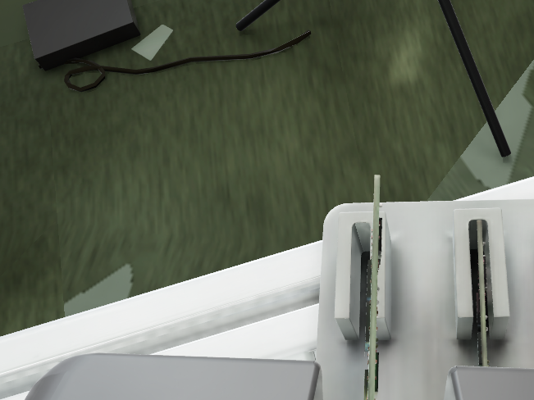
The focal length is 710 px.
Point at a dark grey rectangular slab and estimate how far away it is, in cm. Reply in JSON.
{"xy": [80, 27], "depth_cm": 139.5}
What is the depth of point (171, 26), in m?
1.42
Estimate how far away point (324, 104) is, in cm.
129.2
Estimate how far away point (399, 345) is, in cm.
22.8
